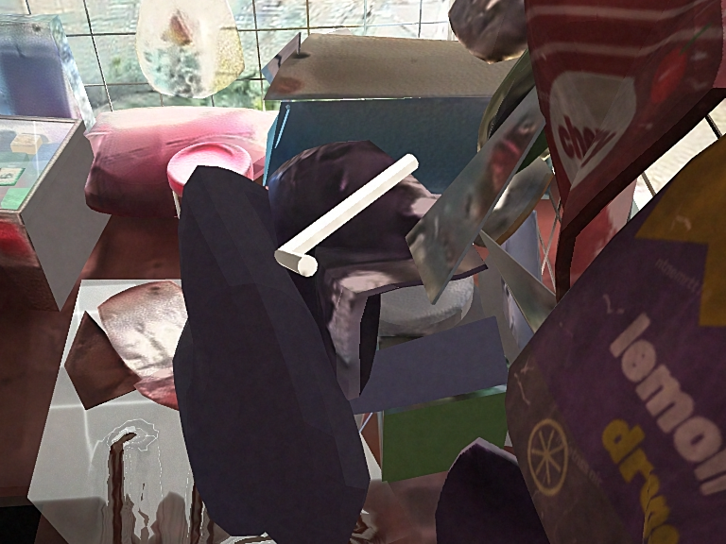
The distance separating the narrow grey strip at (x=458, y=229) and the flat brown scrap at (x=85, y=358) is roughly 507 millimeters.
The camera sees the flat brown scrap at (x=85, y=358) at a depth of 710 millimeters.
The surface at (x=108, y=318) lies at a distance from the surface at (x=254, y=130) of about 247 millimeters.
